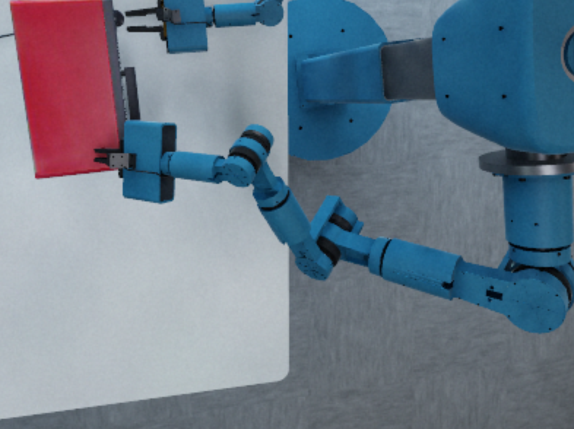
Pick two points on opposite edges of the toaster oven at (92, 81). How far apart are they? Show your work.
Actual size: about 21.1 cm
Endpoints: (22, 91), (135, 75)
Size in pixels = sqrt((135 - 22)^2 + (91 - 75)^2) = 114 px
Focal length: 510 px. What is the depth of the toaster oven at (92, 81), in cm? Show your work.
Distance = focal length * actual size / size in pixels = 510 * 21.1 / 114 = 94.4 cm
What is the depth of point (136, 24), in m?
1.172
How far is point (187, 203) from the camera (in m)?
1.250
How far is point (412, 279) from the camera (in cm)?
91.3
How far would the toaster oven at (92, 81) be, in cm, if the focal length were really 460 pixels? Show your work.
Distance = focal length * actual size / size in pixels = 460 * 21.1 / 114 = 85.1 cm
